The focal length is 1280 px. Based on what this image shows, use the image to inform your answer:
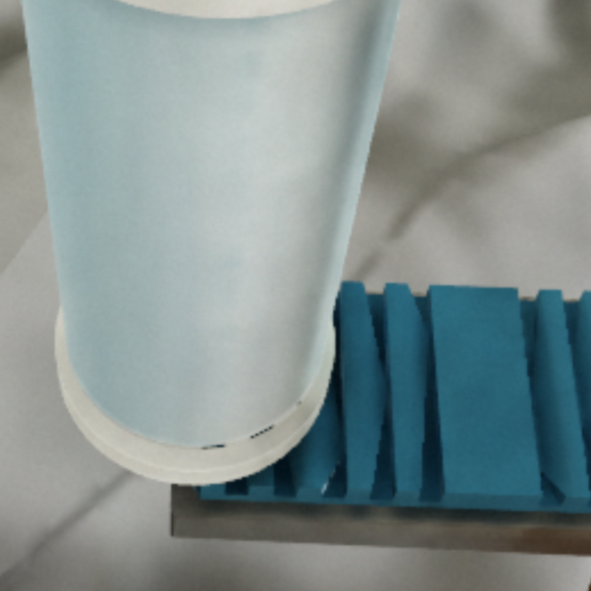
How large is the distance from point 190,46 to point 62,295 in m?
0.04

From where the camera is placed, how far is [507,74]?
0.29 metres

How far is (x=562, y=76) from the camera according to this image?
284 mm

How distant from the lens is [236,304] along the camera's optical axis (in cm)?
8.1

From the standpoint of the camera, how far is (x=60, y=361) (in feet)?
0.34

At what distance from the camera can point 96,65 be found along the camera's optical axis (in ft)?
0.21

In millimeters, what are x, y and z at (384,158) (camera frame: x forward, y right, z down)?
(258, 18, -28)

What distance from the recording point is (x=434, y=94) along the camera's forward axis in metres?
0.28

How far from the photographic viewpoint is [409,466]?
107 mm

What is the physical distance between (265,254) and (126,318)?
1.2 cm

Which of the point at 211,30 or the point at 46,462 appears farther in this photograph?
the point at 46,462

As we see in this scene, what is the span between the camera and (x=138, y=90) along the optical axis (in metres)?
0.06

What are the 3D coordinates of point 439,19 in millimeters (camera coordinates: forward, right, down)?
(290, 32, -63)

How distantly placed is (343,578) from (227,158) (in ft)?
0.50
